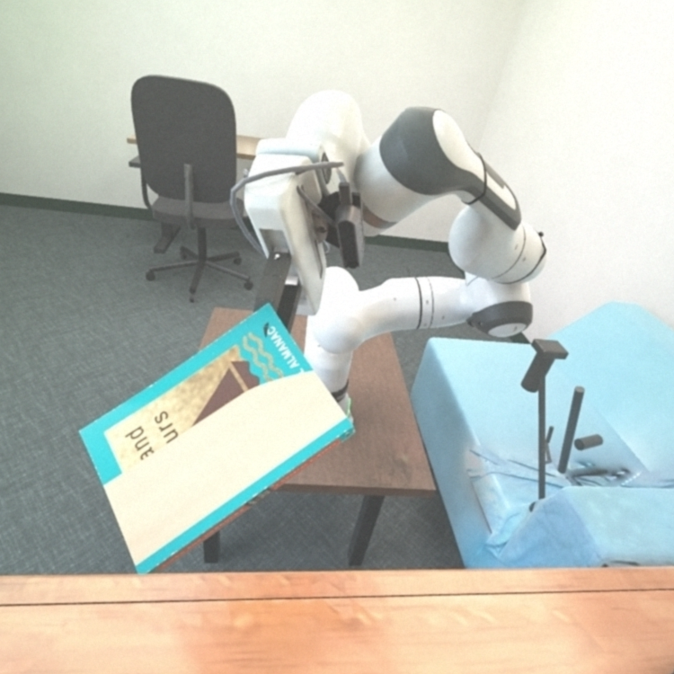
closer one (the surface at (388, 169), the paperback book @ (236, 398)) = the paperback book @ (236, 398)
lens-to-surface at (161, 408) distance = 36.1 centimeters
the surface at (197, 339) z distance from camera = 211.1 centimeters
